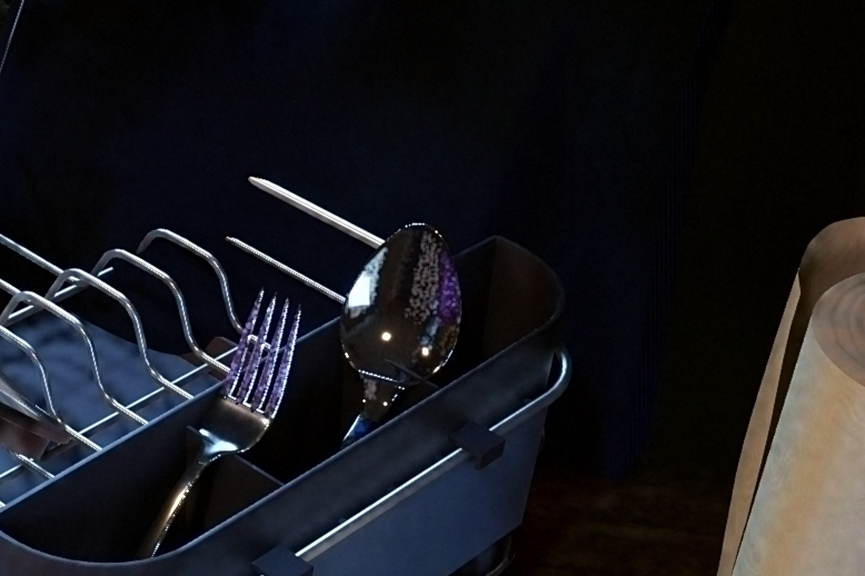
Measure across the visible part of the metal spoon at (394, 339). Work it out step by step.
True span ≈ 4.6 cm
Opposite edges: (340, 337), (455, 342)
Apparent span = √((455 − 340)² + (342 − 337)²) = 115 px
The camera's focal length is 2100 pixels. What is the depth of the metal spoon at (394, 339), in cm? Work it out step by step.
Depth = focal length × true span / apparent span = 2100 × 4.6 / 115 = 84.0 cm
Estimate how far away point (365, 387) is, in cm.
83.9
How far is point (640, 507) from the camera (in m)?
1.021
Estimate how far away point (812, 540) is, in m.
0.635
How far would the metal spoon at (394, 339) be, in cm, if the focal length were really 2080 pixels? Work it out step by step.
Depth = focal length × true span / apparent span = 2080 × 4.6 / 115 = 83.2 cm
